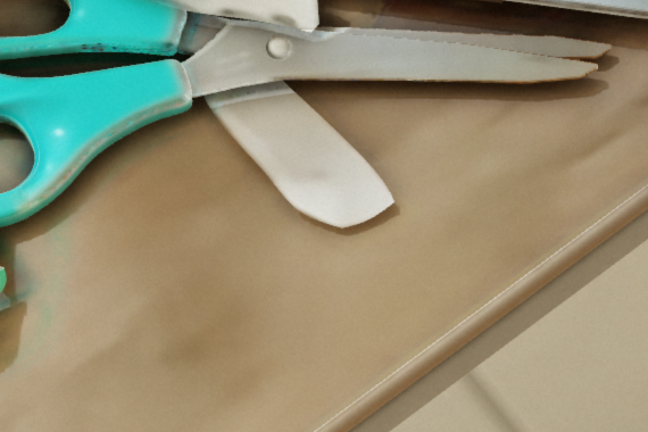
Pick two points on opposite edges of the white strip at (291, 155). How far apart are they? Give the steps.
Actual size ≈ 2.3 cm
Endpoints: (269, 177), (327, 122)
Size in pixels = √((327 − 269)² + (177 − 122)²) = 80 px
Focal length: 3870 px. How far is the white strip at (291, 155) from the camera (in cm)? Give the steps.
Distance from the camera = focal length × actual size / size in pixels = 3870 × 2.3 / 80 = 111.3 cm
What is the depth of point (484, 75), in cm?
108.8
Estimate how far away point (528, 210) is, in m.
1.082
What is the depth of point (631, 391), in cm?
184.1
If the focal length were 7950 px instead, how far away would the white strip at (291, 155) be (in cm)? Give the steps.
Distance from the camera = focal length × actual size / size in pixels = 7950 × 2.3 / 80 = 228.6 cm
